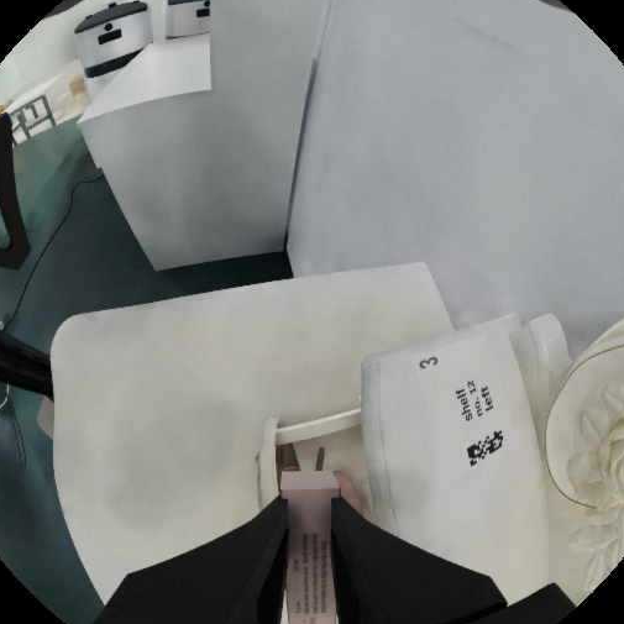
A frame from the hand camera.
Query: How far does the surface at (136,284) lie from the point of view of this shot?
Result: 40.3 inches
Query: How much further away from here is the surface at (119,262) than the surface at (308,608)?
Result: 38.7 inches
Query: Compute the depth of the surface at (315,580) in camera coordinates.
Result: 2.7 inches
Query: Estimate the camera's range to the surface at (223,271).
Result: 43.8 inches
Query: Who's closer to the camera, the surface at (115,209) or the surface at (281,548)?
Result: the surface at (281,548)
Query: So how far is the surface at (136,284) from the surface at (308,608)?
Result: 49.1 inches
